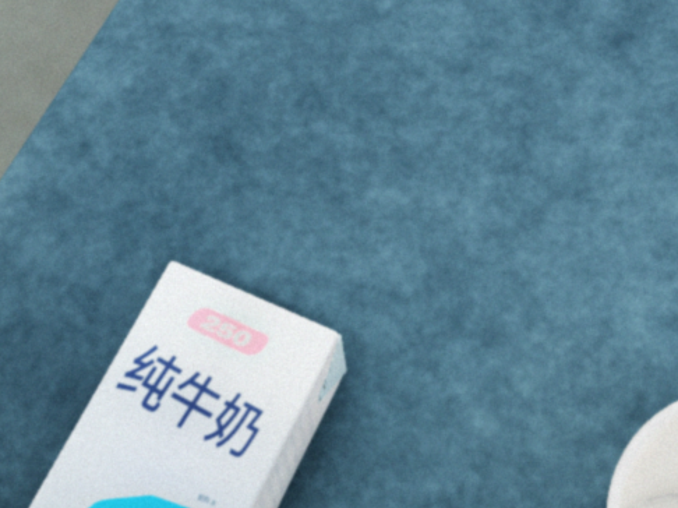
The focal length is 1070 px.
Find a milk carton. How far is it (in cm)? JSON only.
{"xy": [147, 452], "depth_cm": 33.6}
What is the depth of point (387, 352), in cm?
38.9
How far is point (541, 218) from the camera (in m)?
0.406
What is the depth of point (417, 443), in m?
0.376
